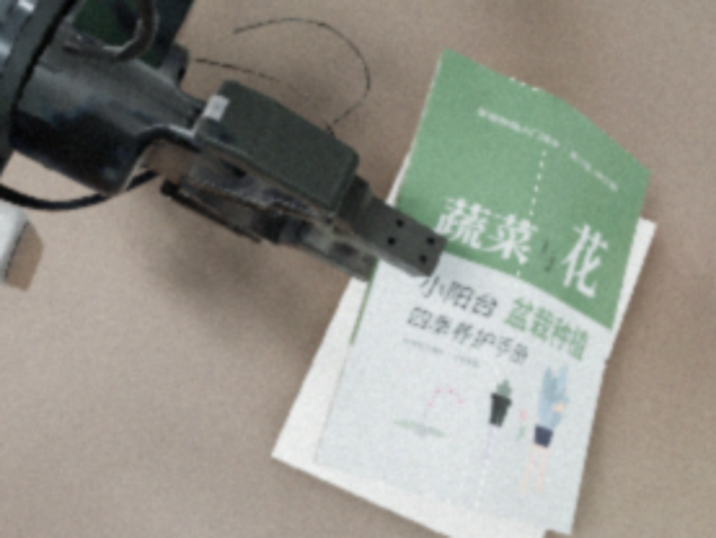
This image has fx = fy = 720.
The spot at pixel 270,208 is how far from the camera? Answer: 310 millimetres
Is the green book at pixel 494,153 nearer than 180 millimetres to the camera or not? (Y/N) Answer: N
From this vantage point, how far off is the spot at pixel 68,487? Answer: 482 millimetres
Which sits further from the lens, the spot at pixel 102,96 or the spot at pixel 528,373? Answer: The spot at pixel 528,373
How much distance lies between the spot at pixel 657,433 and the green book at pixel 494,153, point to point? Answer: 220 millimetres
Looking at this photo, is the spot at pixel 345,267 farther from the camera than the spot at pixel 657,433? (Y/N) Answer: N
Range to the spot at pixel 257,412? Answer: 486 millimetres
